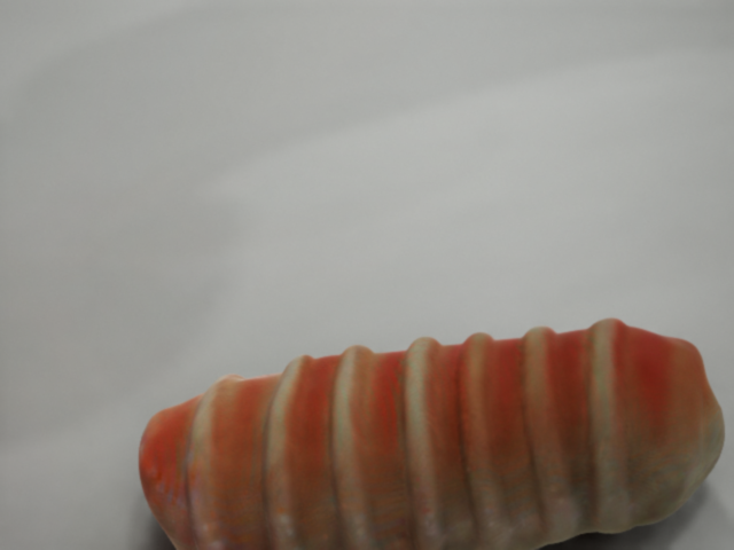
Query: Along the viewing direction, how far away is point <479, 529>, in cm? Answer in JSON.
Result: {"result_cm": 44.7}
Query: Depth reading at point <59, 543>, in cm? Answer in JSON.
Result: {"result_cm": 49.8}
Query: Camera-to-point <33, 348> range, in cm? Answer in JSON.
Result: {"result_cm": 57.5}
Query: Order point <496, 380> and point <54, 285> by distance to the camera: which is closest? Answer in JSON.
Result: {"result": "point <496, 380>"}
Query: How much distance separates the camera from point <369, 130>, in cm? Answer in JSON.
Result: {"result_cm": 64.6}
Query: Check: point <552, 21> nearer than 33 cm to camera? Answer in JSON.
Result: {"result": false}
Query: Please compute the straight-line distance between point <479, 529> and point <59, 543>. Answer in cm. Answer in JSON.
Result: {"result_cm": 12.3}
